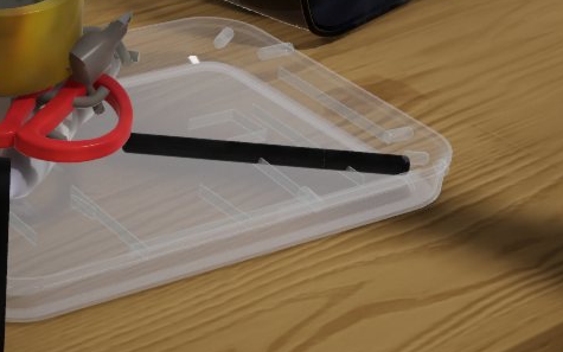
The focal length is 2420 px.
> what depth is the pen @ [166, 145] at
115.2 centimetres
> Give an estimate of the distance between the spot at pixel [76, 100] and the pen @ [166, 145].
5.5 centimetres
> Find the depth of the red scissors @ [45, 122].
109.5 centimetres
